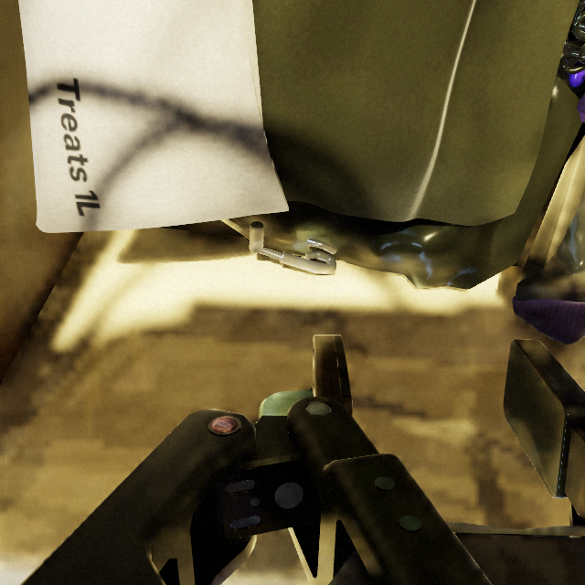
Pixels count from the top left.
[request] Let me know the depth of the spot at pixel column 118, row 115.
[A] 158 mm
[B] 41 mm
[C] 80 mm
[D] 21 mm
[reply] [A]
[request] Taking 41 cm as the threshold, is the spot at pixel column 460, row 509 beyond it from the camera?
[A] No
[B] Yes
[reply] [A]
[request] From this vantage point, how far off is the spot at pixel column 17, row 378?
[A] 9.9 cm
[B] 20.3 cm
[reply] [B]
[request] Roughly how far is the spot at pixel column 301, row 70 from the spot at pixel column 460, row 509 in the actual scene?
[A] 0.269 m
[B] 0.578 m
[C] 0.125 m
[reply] [C]
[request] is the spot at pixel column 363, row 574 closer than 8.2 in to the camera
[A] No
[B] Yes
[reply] [B]
